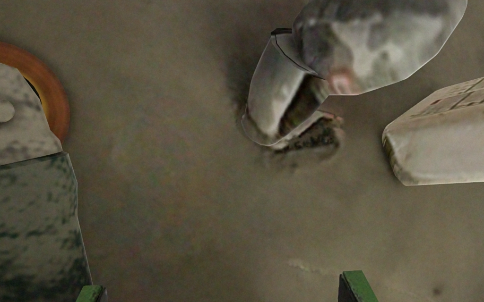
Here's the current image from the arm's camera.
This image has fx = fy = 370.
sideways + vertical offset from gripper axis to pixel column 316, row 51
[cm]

8.5 to the right, then 7.8 up

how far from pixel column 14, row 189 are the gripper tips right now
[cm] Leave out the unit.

14.6

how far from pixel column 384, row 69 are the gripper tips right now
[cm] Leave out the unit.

24.0

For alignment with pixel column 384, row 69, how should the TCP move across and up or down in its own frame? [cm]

13.9 to the right, then 6.4 up

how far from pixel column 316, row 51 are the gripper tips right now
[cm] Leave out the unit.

23.5

